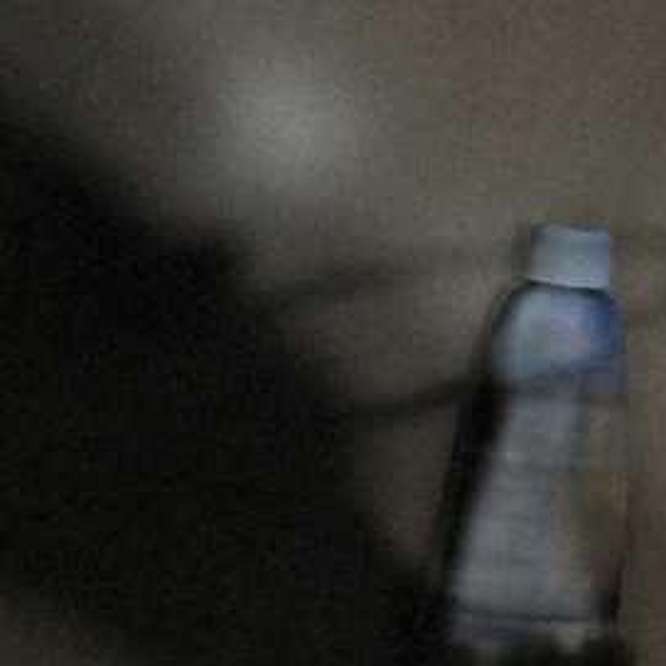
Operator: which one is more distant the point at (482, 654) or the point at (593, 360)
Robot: the point at (482, 654)
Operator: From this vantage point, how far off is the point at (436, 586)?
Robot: 0.143m
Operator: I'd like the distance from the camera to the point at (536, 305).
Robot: 0.121m
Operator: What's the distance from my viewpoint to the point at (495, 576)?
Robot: 0.138m
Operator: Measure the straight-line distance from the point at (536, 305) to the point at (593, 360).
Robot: 0.015m
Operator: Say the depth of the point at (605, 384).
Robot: 0.124m
